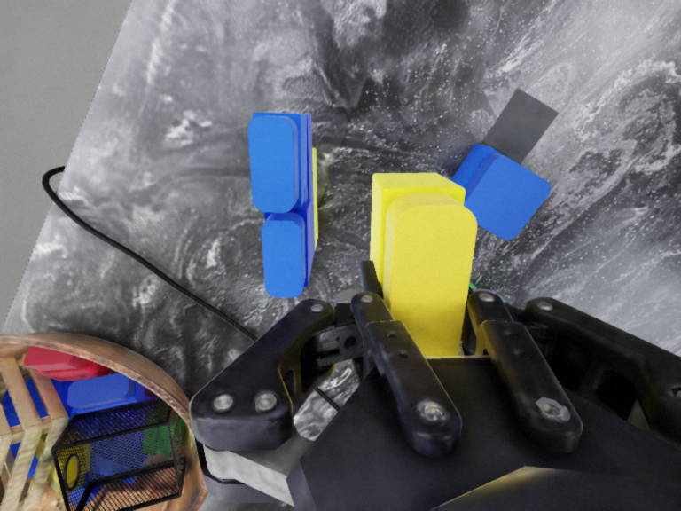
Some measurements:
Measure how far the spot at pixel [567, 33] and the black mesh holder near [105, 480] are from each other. 69.1 centimeters
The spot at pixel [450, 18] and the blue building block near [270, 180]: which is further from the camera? The spot at pixel [450, 18]
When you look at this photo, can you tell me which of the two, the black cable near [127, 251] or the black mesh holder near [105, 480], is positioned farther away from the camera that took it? The black mesh holder
